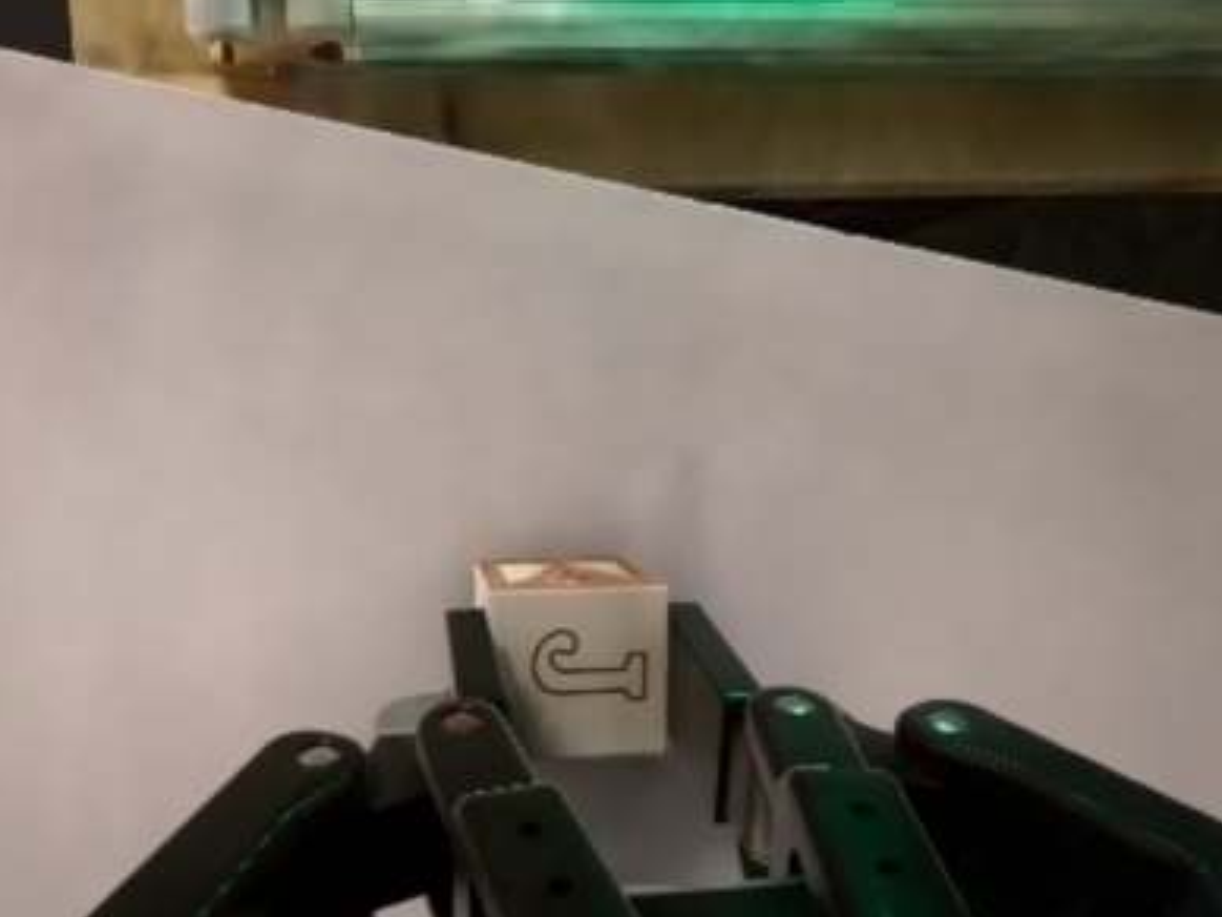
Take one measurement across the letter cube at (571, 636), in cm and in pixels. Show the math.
Real size ≈ 3.7 cm
Opposite edges: (571, 557), (571, 758)
Apparent size = 758 − 557 = 201 px
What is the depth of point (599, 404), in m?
0.188
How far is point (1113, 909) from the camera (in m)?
0.112
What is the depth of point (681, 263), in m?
0.186
